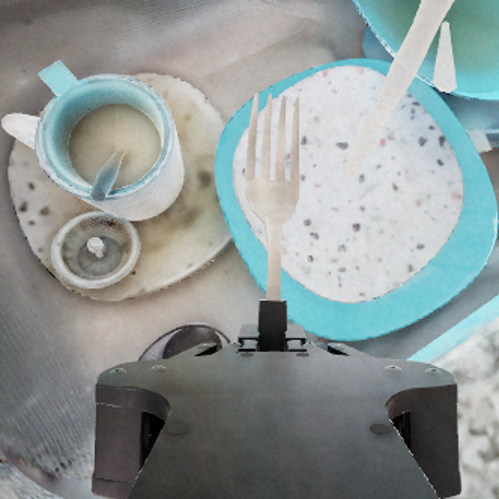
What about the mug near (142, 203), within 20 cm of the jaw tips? Yes
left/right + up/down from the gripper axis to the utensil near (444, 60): Right: 14 cm, up: 18 cm
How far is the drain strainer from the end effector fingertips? Around 21 cm
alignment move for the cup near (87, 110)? Left: 13 cm, up: 13 cm
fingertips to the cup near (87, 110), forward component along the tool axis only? Around 10 cm
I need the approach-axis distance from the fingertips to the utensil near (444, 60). Around 14 cm
